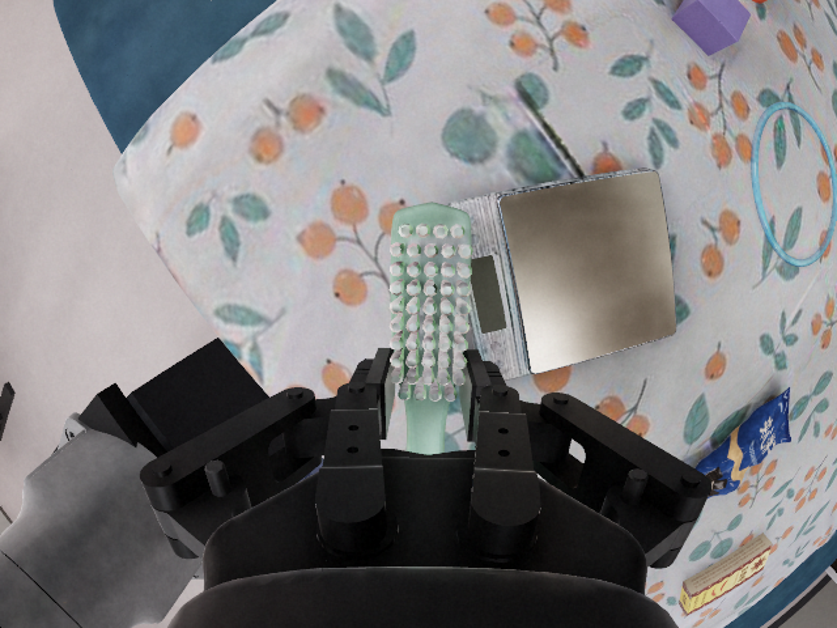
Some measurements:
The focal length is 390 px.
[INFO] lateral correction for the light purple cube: Right.
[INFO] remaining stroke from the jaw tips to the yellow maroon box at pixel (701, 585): 4.3 cm.
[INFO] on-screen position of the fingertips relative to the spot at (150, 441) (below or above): Above.
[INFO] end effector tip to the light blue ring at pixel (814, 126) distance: 36.8 cm.
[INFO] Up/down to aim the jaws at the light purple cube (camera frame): Up.
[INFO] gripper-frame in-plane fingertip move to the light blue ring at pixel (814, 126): Right: 31.9 cm, up: 16.9 cm.
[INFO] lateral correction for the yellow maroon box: Right.
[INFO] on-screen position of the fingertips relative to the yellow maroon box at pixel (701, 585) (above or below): Above.
